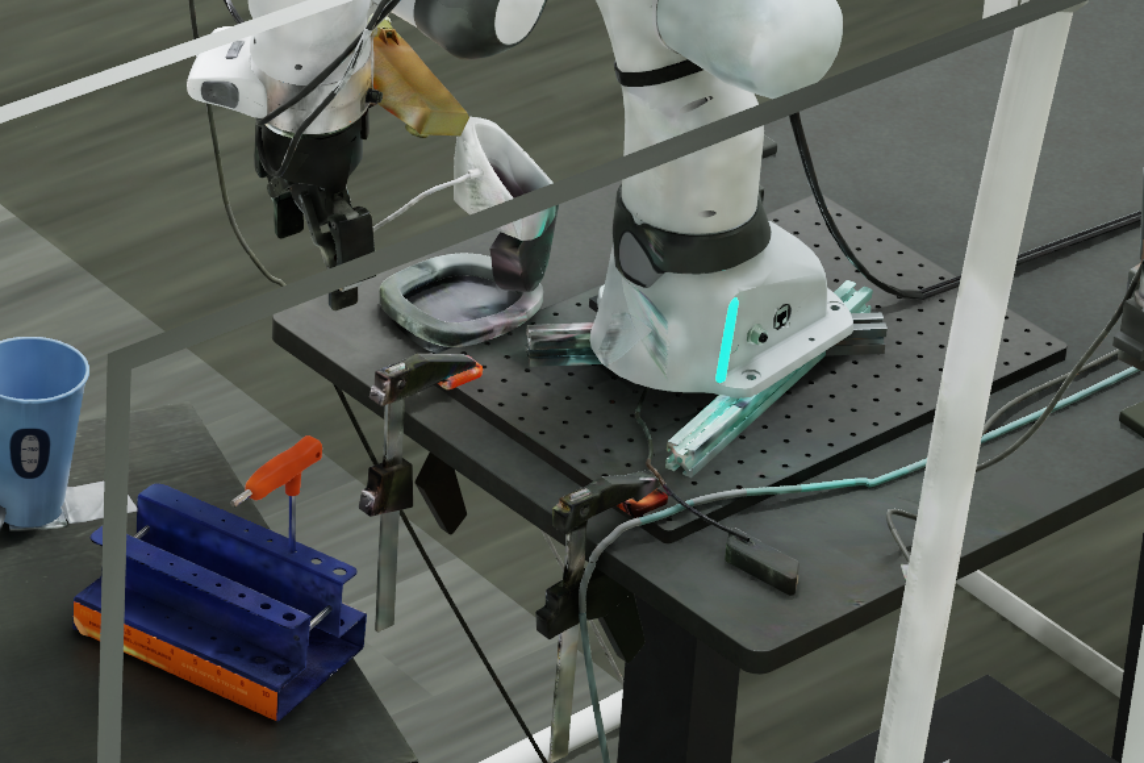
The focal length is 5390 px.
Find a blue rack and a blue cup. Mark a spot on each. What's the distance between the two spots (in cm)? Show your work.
Blue rack: at (280, 622), depth ≈ 402.4 cm
Blue cup: at (24, 436), depth ≈ 417.6 cm
Gap across the image ≈ 24.5 cm
Depth gap = 417.6 − 402.4 = 15.2 cm
Straight-line distance = √(gap across the image² + depth gap²) = √(24.5² + 15.2²) = 28.8 cm
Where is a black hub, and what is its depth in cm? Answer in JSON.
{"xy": [746, 551], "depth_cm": 421.9}
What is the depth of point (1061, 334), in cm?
454.2
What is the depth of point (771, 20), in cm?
414.5
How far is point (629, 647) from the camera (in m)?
4.348
